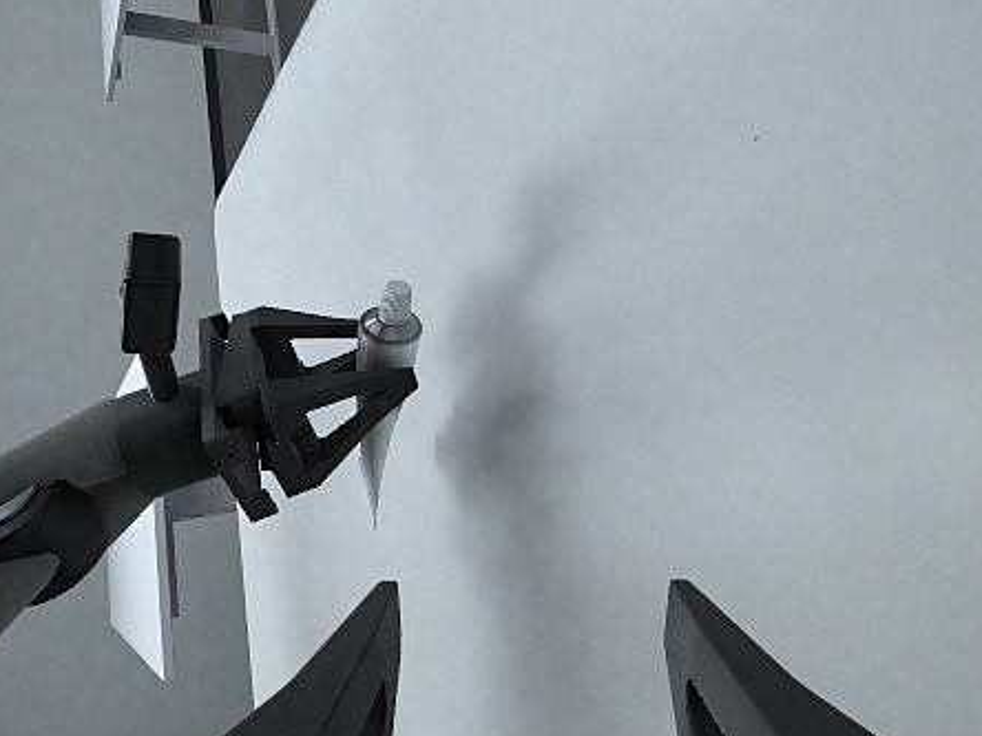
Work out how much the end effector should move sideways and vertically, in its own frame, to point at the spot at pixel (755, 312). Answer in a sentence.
The alignment correction needed for the spot at pixel (755, 312) in the gripper frame is 8.7 cm right and 1.3 cm down.
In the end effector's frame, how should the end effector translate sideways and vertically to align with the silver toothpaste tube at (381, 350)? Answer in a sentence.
The gripper should go 7.0 cm left and 7.3 cm down.
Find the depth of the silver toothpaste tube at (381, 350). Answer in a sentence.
The depth is 38.7 cm.
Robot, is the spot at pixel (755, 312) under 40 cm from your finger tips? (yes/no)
Yes
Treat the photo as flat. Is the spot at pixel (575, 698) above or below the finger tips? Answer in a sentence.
The spot at pixel (575, 698) appears below the finger tips in the photo.
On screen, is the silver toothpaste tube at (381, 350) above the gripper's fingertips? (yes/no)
Yes.
